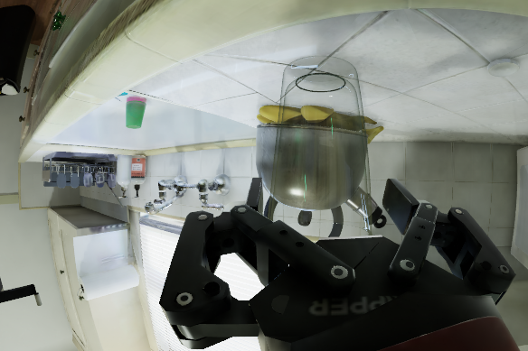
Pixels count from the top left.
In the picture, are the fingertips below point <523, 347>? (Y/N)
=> N
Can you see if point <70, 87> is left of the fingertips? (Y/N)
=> Y
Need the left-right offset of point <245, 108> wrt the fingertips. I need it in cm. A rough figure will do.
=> 8cm left
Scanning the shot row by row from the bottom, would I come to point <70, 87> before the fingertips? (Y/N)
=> N
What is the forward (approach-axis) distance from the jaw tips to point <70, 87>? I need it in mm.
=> Approx. 43mm
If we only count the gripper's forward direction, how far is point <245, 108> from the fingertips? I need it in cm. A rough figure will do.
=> Approx. 18cm
